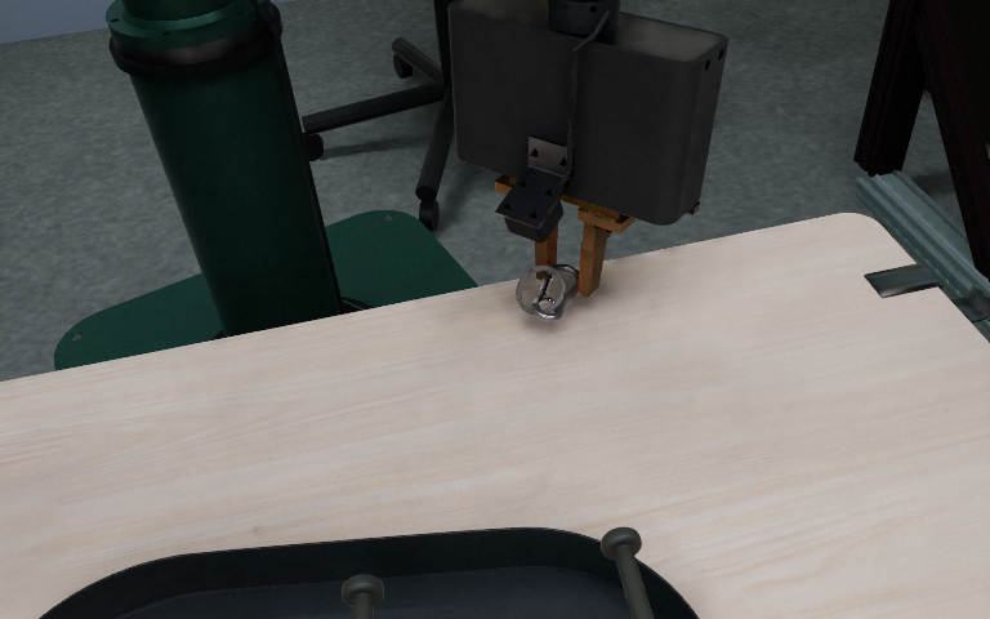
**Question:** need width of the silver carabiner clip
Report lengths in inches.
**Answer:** 1.5

